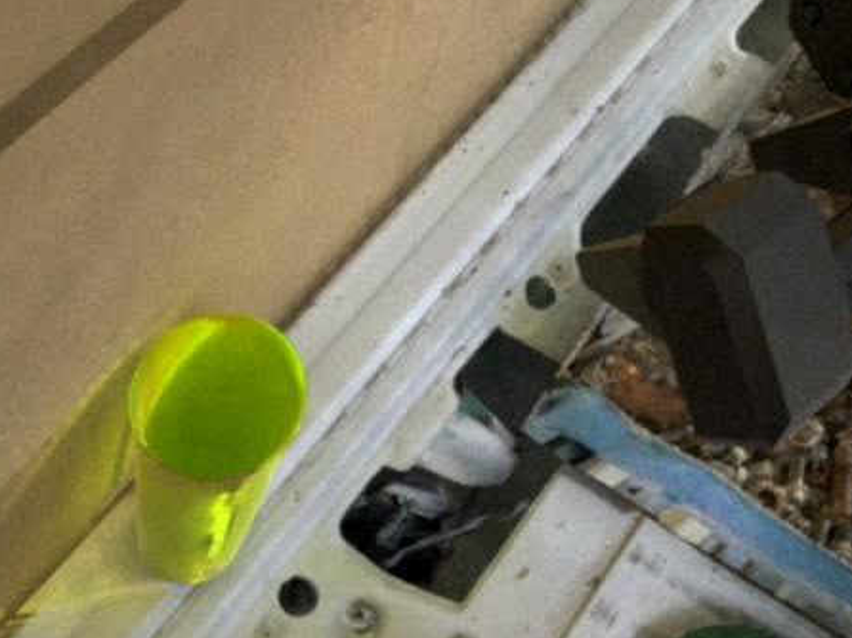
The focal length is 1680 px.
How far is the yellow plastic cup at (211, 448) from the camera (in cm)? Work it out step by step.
Actual size ~ 6.8 cm
Edges: (128, 407), (270, 478)
Size in the image = sqrt((270 - 128)**2 + (478 - 407)**2) = 159 px
Distance = focal length * actual size / size in the image = 1680 * 6.8 / 159 = 71.8 cm
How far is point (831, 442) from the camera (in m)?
0.895
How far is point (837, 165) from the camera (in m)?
0.539
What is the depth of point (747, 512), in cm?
82.2
